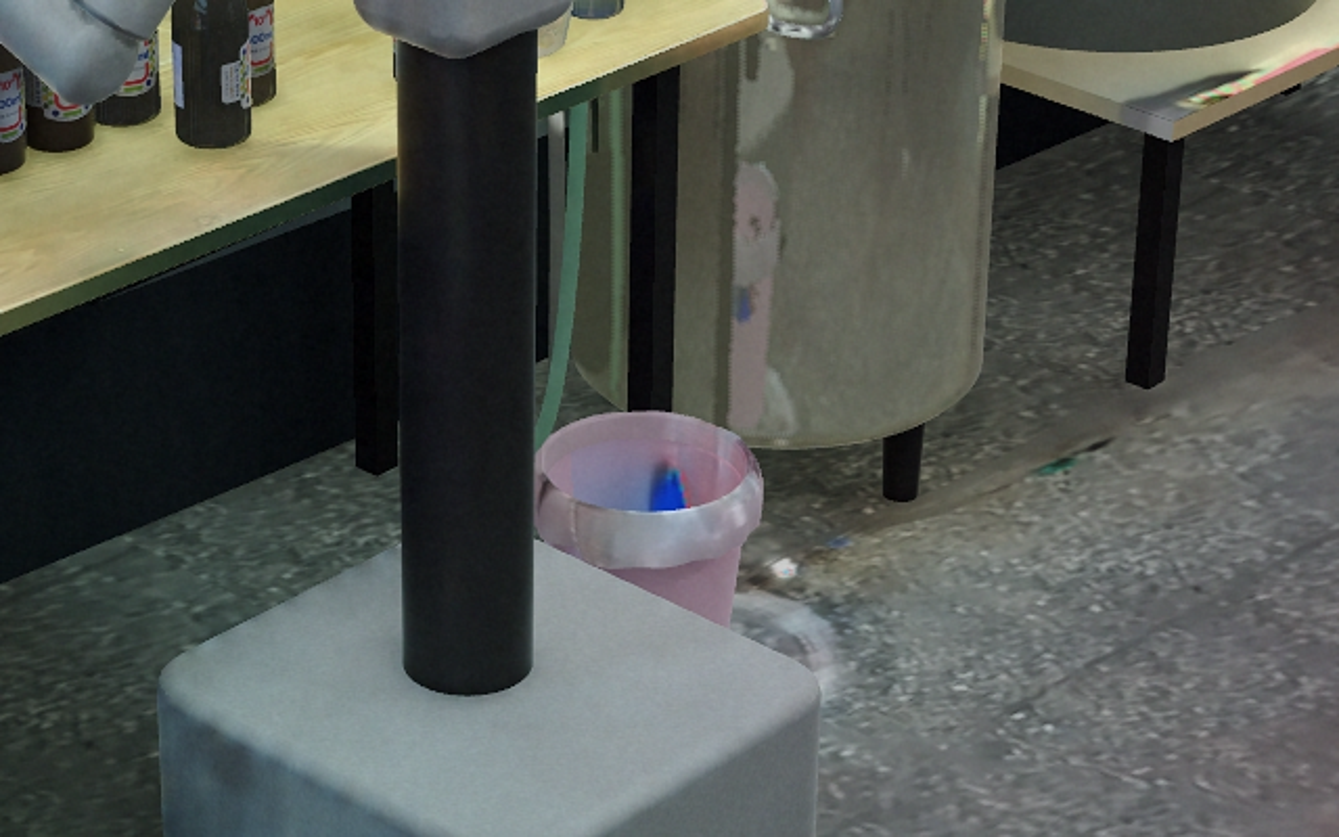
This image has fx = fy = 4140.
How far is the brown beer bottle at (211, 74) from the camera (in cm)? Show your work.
Real span ≈ 7.4 cm
Edges: (174, 74), (250, 74)
Apparent span = 250 − 174 = 76 px
Depth = focal length × real span / apparent span = 4140 × 7.4 / 76 = 403.1 cm
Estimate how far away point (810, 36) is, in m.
4.565
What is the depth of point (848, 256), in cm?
473.3
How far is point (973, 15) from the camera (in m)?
4.698
